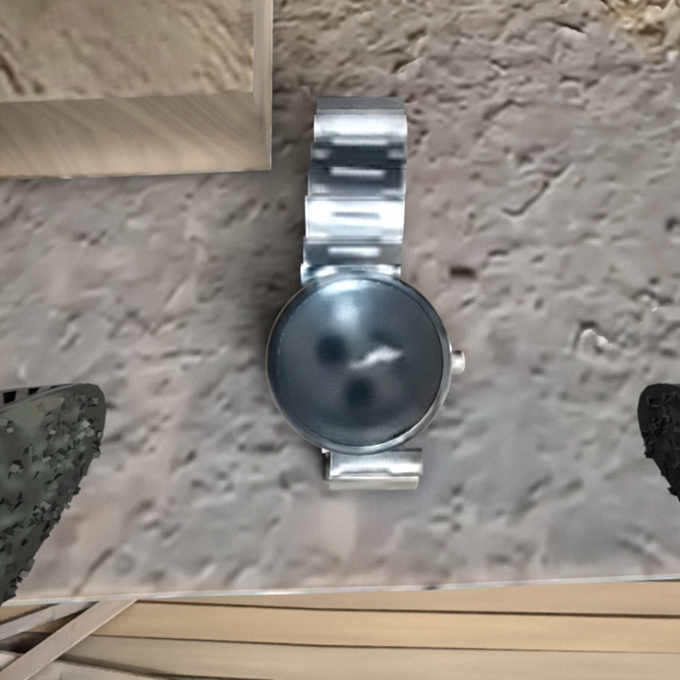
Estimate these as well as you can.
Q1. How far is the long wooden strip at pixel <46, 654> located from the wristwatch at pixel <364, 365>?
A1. 32.4 inches

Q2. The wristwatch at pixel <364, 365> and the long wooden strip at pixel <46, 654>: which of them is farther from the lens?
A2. the long wooden strip

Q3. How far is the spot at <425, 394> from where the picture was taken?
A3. 4.7 inches

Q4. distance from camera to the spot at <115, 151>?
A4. 5.3 inches

